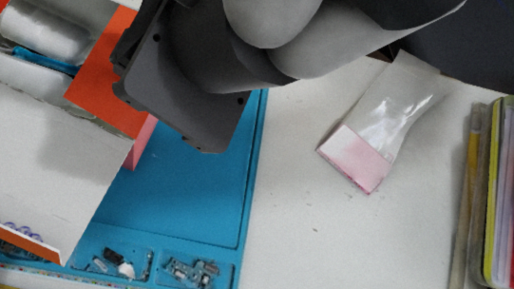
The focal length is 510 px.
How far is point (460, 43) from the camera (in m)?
0.961
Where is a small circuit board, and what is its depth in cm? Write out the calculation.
Pixel: (199, 277)
Opposite edges: (167, 262), (209, 279)
Size in pixels = sqrt((209 - 167)^2 + (279 - 262)^2) = 45 px
Actual size: about 3.5 cm
Depth = focal length * actual size / size in pixels = 510 * 3.5 / 45 = 39.7 cm
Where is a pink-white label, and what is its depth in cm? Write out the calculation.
Pixel: (352, 158)
Opposite edges: (331, 137), (381, 180)
Size in pixels = sqrt((381 - 331)^2 + (180 - 137)^2) = 66 px
Actual size: about 5.7 cm
Depth = focal length * actual size / size in pixels = 510 * 5.7 / 66 = 44.0 cm
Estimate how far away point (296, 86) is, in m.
0.475
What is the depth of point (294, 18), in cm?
19.9
